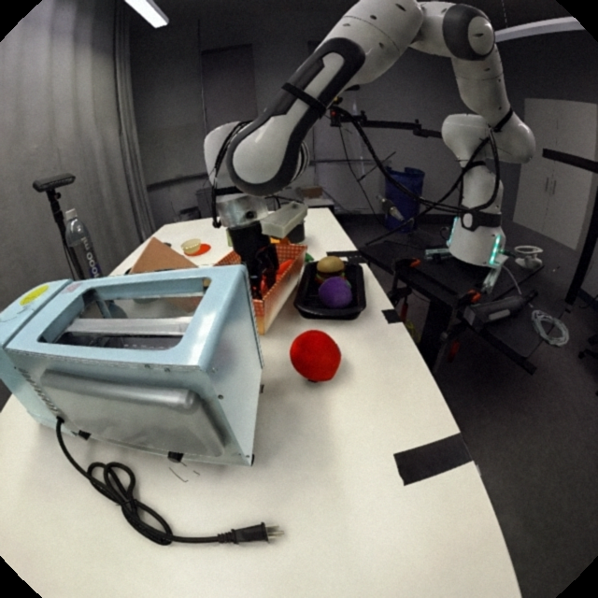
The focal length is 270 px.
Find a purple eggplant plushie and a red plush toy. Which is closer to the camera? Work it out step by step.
Purple eggplant plushie: pixel (335, 298), depth ≈ 54.5 cm
Red plush toy: pixel (314, 350), depth ≈ 38.7 cm
Depths: 38.7 < 54.5
Answer: red plush toy
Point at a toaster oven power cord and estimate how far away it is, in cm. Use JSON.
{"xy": [133, 519], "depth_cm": 20.5}
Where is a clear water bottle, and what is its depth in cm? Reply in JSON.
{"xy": [92, 266], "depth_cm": 59.2}
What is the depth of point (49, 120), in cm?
74.5
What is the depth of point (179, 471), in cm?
29.1
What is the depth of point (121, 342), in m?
0.37
